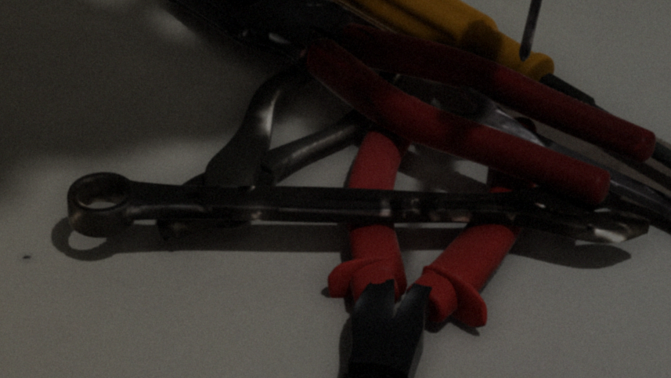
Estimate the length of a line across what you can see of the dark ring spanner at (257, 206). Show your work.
Real span: about 16.1 cm
Edge pixels: (67, 204), (596, 210)
Apparent span = sqrt((596 - 67)^2 + (210 - 204)^2) = 529 px
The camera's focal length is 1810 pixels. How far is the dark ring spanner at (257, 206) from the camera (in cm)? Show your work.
Depth = focal length * real span / apparent span = 1810 * 16.1 / 529 = 55.1 cm
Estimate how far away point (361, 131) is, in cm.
60.4
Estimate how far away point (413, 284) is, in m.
0.529
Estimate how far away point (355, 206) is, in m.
0.548
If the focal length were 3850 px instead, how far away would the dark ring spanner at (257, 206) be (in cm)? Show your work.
Depth = focal length * real span / apparent span = 3850 * 16.1 / 529 = 117.2 cm
